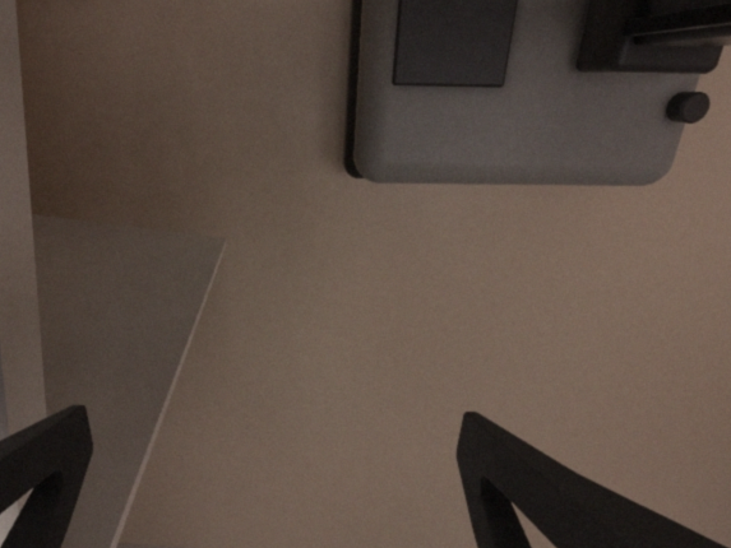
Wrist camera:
Operator: left or right of the jaws: point (x=27, y=241)
Options: left | right
Robot: left
Operator: Is point (x=27, y=241) beyond where the jaws end up after a 0.04 m advance along their pointing direction?
Options: No | Yes
Robot: Yes
Operator: how much up/down does the arm need to go, in the tool frame, to face point (x=27, y=241) straight on
Options: down 0.03 m | up 0.03 m
Robot: up 0.03 m
